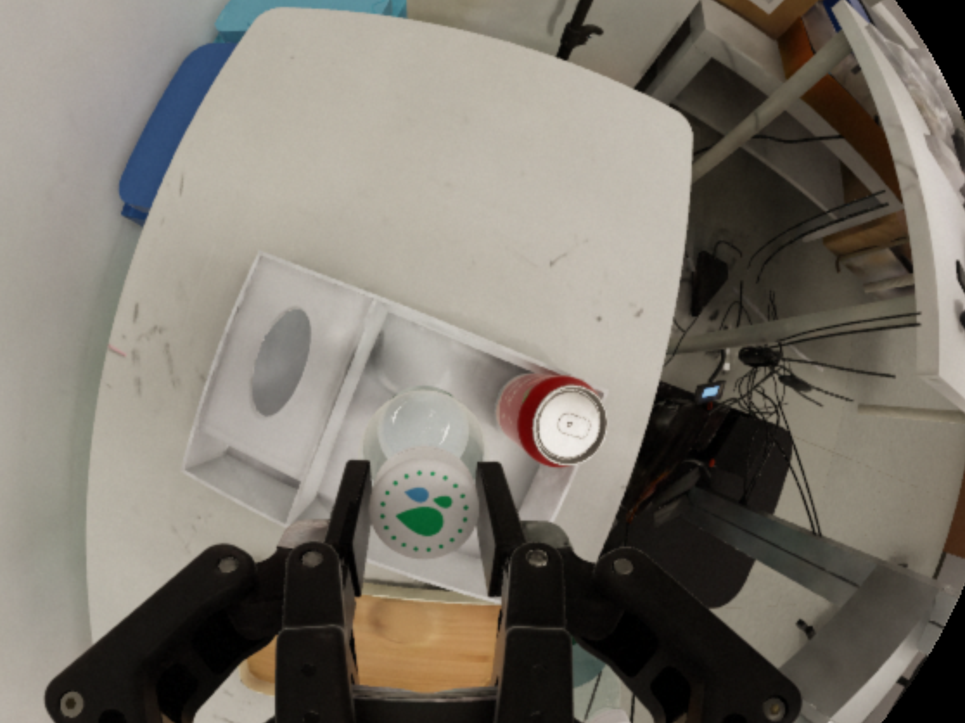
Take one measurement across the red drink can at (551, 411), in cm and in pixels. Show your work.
Real span ≈ 6.2 cm
Endpoints: (551, 375), (551, 466)
Span in the image = 466 − 375 = 91 px
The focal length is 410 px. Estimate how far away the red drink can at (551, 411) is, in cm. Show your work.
Depth = focal length × real span / span in the image = 410 × 6.2 / 91 = 27.9 cm
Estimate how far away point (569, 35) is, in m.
0.447
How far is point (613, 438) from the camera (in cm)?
37.1
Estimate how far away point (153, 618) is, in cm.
5.4
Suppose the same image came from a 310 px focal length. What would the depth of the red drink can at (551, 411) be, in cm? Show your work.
Depth = focal length × real span / span in the image = 310 × 6.2 / 91 = 21.1 cm
